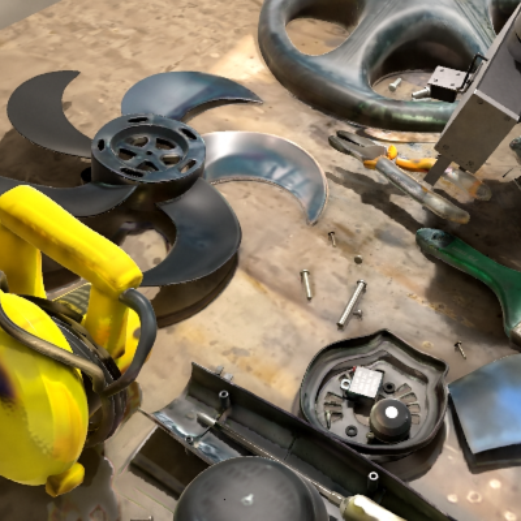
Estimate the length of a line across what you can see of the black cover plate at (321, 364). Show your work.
True span ≈ 12.2 cm
Edge pixels: (314, 358), (439, 428)
Span in the image = √((439 − 314)² + (428 − 358)²) = 143 px
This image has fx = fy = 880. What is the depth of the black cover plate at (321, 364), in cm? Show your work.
Distance = focal length × true span / span in the image = 880 × 12.2 / 143 = 75.1 cm
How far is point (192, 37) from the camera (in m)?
1.108
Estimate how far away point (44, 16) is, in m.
1.134
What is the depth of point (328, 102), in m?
0.993
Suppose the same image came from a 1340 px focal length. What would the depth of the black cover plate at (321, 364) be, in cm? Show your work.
Distance = focal length × true span / span in the image = 1340 × 12.2 / 143 = 114.3 cm
